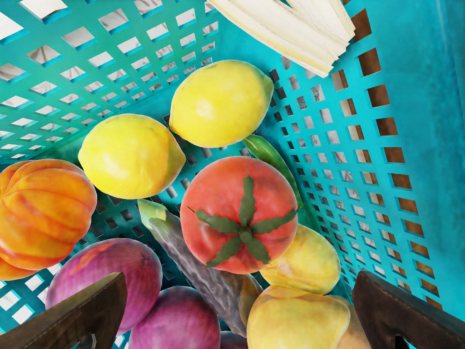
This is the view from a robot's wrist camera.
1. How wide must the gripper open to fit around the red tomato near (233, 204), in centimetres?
6.8 centimetres
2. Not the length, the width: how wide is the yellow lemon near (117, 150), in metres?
0.053 metres
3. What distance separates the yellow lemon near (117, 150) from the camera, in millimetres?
105 millimetres
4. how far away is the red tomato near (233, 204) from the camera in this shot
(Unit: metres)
0.101 metres
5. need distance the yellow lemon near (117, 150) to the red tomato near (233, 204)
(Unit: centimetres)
6.7 centimetres
